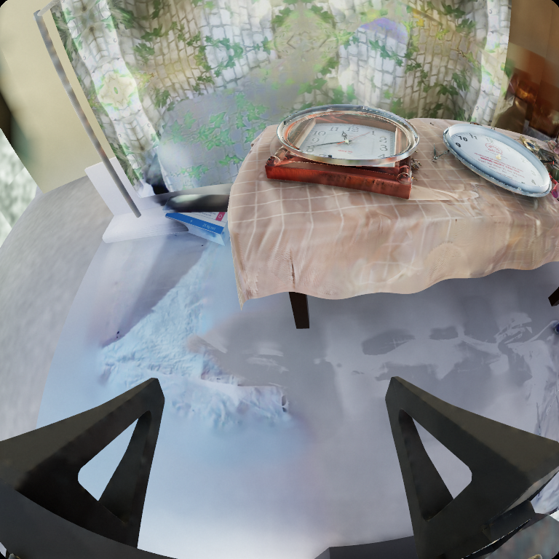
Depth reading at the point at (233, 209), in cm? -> Around 43.6 centimeters.
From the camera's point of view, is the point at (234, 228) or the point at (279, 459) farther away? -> The point at (279, 459).
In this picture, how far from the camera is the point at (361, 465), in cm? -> Around 55.5 centimeters.
